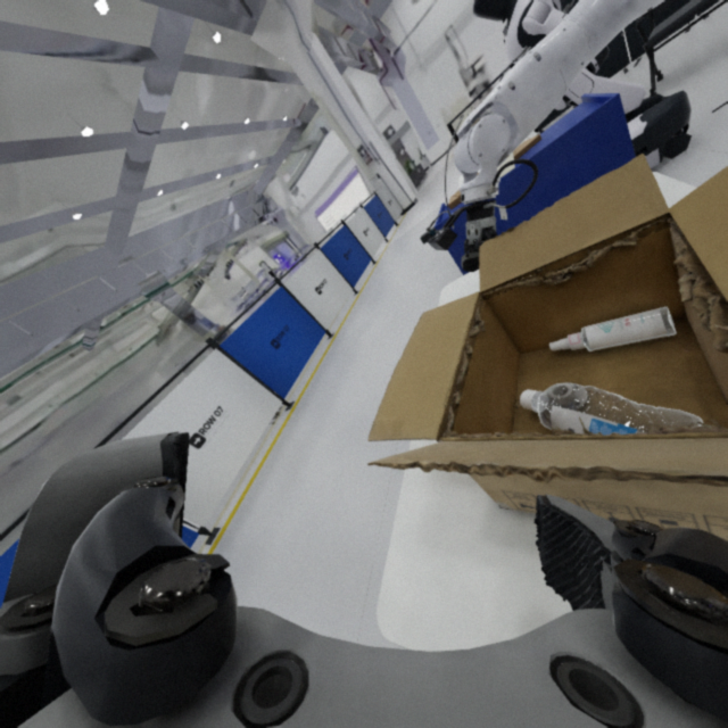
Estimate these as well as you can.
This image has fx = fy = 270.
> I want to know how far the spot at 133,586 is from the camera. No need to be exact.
2 centimeters
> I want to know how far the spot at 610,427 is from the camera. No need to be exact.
30 centimeters
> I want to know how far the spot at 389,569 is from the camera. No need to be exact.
41 centimeters
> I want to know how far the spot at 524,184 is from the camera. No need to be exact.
105 centimeters
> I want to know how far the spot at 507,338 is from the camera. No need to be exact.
50 centimeters
